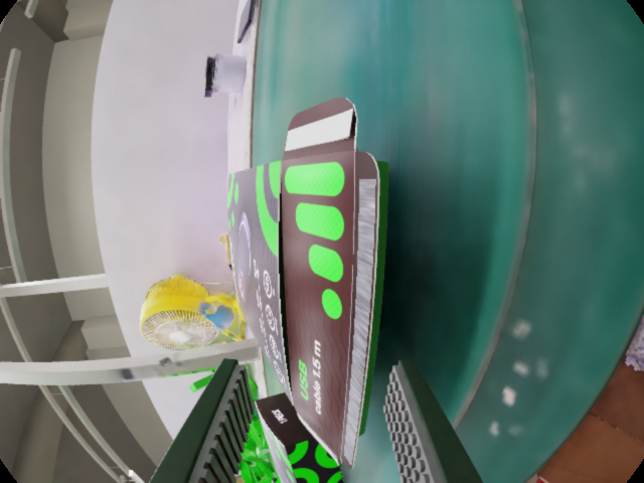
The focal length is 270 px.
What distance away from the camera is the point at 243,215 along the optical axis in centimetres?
20.9

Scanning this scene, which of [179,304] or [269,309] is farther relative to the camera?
[179,304]

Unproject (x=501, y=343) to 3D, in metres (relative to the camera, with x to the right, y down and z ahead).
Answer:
(0.071, 0.040, 0.083)

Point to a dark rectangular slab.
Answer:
(247, 23)

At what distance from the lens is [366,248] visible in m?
0.081

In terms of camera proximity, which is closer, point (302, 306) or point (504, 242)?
point (504, 242)

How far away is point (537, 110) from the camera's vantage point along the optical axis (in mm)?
61

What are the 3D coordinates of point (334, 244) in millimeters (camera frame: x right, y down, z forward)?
(5, 1, 97)

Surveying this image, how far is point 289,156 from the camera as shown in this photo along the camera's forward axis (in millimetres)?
119

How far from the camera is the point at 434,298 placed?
4.70 inches

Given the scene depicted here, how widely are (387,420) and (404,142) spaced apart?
0.402 feet

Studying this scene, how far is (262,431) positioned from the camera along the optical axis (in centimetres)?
63.3

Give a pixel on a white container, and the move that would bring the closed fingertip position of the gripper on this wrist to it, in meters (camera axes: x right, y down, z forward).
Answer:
(221, 83), offset (-0.186, -0.345, 0.339)

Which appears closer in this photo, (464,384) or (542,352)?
(542,352)

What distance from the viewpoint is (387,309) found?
0.498 feet

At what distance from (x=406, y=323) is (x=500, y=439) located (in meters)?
0.082

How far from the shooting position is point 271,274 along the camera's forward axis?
0.148 m

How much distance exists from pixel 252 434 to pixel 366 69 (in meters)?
0.862

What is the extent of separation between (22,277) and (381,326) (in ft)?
4.948
